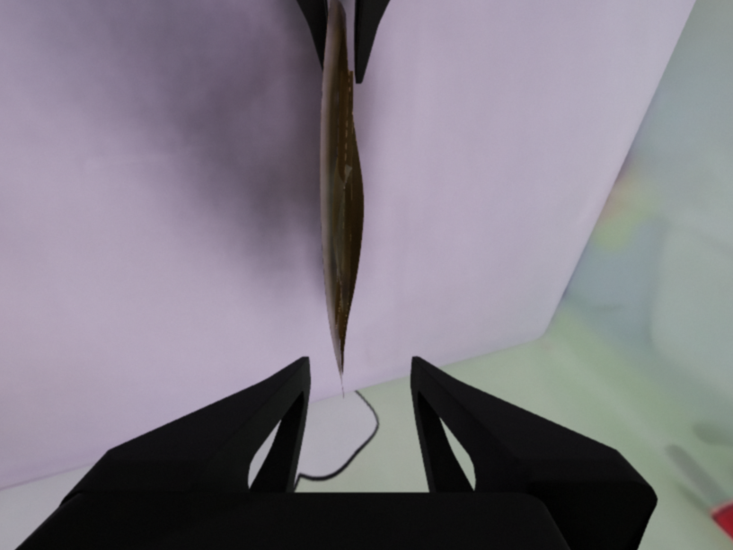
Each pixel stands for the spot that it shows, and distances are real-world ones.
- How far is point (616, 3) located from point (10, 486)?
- 77.1 centimetres.
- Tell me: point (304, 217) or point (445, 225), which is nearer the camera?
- Point (304, 217).
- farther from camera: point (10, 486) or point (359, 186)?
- Point (10, 486).
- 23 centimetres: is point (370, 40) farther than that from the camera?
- Nope.
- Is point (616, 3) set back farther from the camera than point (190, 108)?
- Yep.
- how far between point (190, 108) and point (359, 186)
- 13.0 centimetres.
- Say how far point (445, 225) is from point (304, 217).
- 14.7 centimetres.
